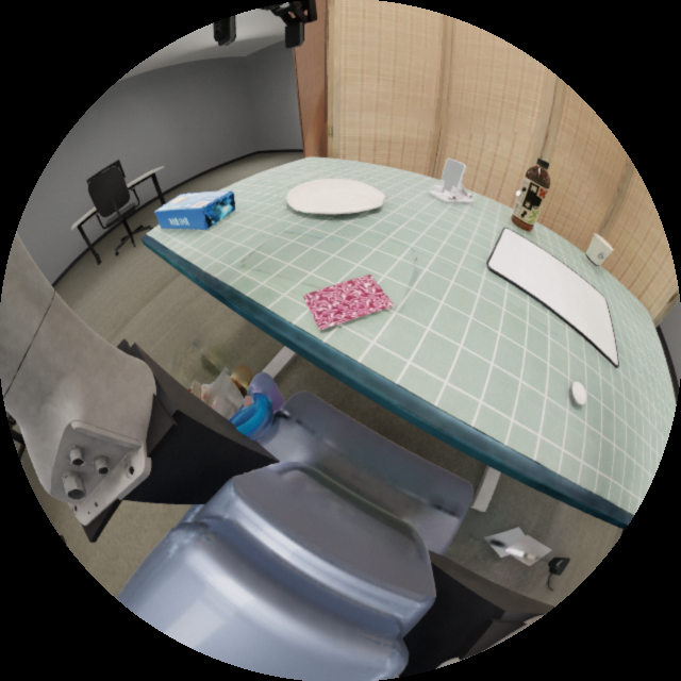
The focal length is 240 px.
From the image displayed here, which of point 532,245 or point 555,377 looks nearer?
point 555,377

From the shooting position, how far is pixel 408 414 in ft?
0.617

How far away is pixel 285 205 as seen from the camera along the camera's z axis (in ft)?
1.366

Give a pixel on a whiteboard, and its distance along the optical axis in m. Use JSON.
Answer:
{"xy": [541, 286], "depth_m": 0.273}

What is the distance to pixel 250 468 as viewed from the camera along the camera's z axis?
388 mm

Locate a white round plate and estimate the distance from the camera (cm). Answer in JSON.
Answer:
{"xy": [332, 201], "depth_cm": 41.3}

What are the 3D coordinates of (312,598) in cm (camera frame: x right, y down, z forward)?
(-2.1, 19.4, 9.9)

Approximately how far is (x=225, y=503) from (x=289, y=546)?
0.244 ft

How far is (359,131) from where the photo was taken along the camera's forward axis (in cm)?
65.8

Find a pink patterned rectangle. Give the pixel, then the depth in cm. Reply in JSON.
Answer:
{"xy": [325, 311], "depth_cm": 24.3}

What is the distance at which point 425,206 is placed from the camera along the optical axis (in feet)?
1.357

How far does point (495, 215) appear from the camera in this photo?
42.7 centimetres

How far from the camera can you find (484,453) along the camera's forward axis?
15.8cm

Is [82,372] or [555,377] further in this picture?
[555,377]

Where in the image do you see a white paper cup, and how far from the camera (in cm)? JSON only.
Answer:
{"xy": [592, 254], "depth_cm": 33.0}

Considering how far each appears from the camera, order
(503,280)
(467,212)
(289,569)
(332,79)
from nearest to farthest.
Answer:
(289,569), (503,280), (467,212), (332,79)

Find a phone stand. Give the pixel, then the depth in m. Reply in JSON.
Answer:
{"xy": [454, 193], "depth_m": 0.419}

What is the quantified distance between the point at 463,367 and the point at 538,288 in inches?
8.98

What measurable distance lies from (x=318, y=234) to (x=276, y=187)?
30.5cm

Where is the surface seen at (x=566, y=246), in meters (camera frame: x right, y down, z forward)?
(0.609, -0.254, 0.389)

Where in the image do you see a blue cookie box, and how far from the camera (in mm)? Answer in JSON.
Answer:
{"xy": [183, 209], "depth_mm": 352}

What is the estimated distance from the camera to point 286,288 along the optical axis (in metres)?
0.267

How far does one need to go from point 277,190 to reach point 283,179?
0.110m
